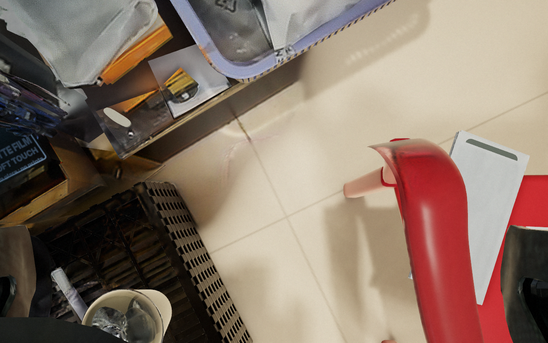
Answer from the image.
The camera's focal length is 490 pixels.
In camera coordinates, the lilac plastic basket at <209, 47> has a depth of 58 cm.
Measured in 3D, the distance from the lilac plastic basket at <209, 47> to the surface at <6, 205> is 36 cm.
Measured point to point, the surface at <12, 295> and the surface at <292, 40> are 52 cm apart.
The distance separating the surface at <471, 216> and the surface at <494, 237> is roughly 3 cm.
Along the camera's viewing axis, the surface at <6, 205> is 66 cm out.
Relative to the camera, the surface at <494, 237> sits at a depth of 54 cm.
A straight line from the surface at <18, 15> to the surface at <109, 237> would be 31 cm long.
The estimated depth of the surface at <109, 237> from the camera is 68 cm.
